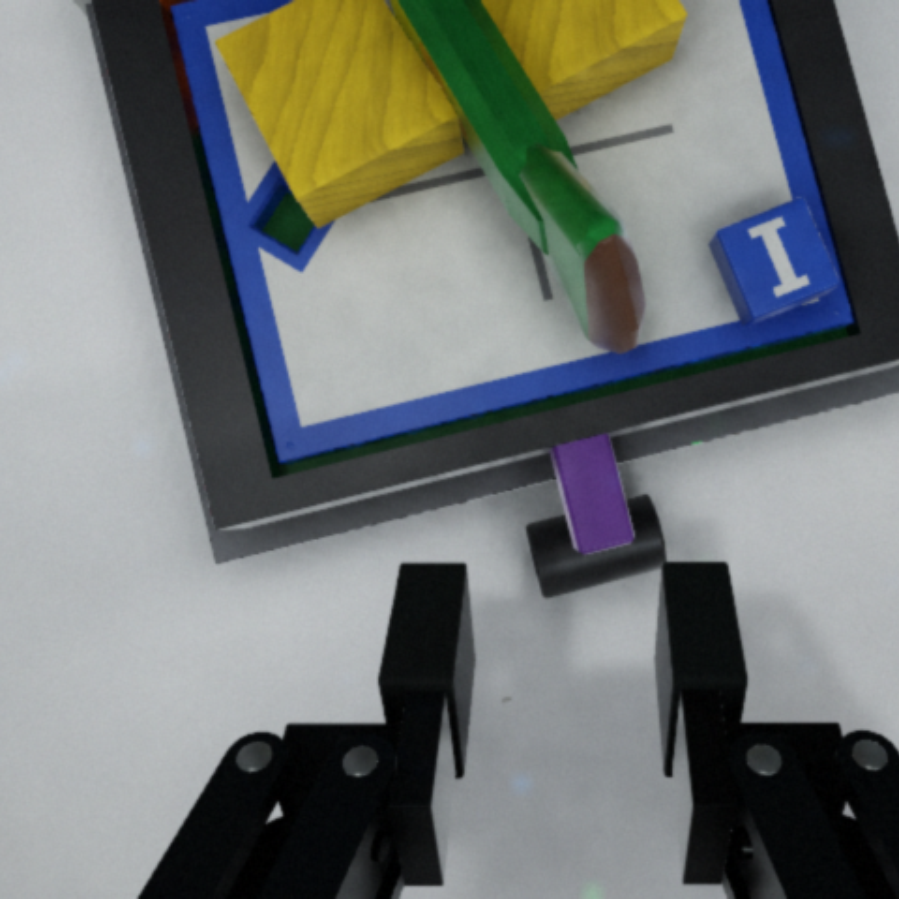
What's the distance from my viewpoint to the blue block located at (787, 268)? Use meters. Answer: 0.162
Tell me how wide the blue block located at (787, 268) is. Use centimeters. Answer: 1.7
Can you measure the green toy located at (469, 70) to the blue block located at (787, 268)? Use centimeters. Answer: 5.9
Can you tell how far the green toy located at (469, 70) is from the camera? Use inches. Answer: 5.7
